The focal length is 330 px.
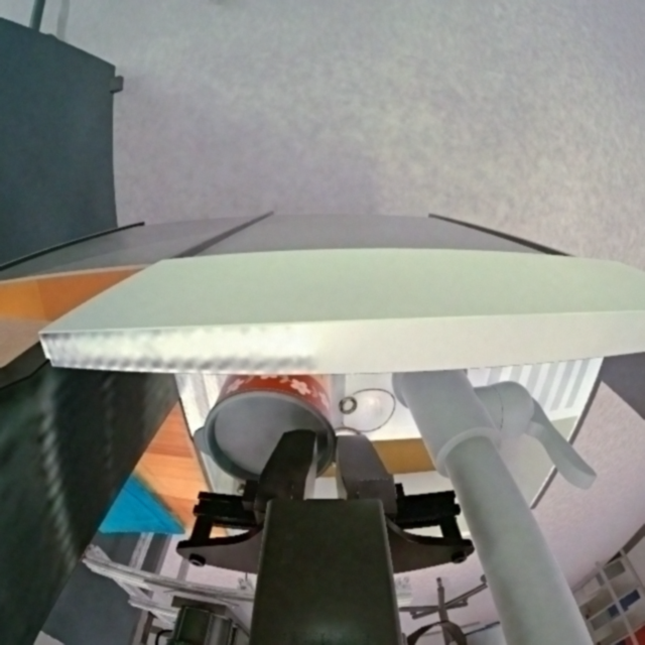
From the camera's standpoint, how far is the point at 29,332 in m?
0.17

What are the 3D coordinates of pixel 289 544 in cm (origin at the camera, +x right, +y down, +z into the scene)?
(-0.7, 4.7, 5.8)

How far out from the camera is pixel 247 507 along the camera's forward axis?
102mm

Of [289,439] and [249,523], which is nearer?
[249,523]

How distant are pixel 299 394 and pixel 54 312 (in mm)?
195

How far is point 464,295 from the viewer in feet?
0.33

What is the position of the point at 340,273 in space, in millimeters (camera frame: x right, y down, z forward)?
(7, -19, 129)

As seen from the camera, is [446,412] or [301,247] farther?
[301,247]

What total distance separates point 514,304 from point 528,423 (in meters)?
0.10

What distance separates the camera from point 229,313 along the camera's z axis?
0.09m

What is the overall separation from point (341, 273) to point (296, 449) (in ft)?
0.24

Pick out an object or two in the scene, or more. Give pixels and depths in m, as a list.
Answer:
- tap lever (559, 450): 0.122 m
- tap spout (485, 488): 0.104 m
- metal rings (342, 401): 0.205 m

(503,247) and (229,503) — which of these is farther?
(503,247)

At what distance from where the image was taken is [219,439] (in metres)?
0.15

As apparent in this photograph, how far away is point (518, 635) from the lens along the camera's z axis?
0.05 m

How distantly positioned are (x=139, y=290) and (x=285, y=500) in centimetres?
10.0

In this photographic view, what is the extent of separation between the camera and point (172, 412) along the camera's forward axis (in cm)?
21.4

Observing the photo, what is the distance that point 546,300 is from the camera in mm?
96
